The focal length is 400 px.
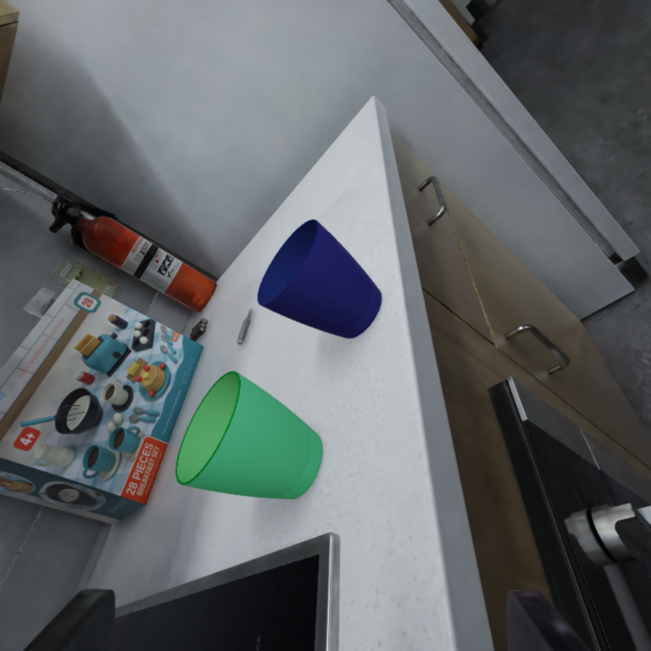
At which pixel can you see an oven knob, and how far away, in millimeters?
[608, 525], 285 millimeters

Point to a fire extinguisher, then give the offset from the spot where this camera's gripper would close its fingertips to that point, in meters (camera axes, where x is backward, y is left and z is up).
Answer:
(141,261), offset (-0.755, 0.390, 0.204)

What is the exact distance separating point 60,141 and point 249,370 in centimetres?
71.9

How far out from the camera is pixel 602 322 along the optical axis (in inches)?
42.72

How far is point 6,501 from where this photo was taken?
0.58 m

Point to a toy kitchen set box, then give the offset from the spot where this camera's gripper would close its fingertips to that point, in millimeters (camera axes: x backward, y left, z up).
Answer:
(92, 370), offset (-484, 337, 2)

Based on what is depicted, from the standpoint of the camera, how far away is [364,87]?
2.433 ft

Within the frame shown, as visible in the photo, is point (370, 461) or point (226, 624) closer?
point (370, 461)

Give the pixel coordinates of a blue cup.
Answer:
(308, 274)

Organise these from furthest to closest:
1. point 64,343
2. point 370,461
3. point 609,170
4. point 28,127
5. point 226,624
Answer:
point 609,170
point 28,127
point 64,343
point 226,624
point 370,461

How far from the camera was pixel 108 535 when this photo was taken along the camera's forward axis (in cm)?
61.6

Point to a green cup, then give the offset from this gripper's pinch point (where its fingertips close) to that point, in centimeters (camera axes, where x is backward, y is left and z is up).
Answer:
(223, 441), offset (-12.9, 5.5, 0.0)

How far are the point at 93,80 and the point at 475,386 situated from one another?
861 millimetres

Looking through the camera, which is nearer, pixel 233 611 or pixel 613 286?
pixel 233 611

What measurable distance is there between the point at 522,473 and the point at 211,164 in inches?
32.03

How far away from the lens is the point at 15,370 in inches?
20.46

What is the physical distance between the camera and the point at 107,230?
32.34 inches

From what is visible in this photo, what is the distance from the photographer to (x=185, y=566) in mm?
363

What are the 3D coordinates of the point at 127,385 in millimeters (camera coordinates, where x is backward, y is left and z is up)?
(-606, 301, -91)

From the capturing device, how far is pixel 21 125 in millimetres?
807

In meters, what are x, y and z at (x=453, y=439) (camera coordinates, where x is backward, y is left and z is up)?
(-0.280, -0.090, -0.080)

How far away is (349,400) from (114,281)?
80.6 cm

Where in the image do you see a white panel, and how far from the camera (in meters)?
(444, 48), 0.699 meters
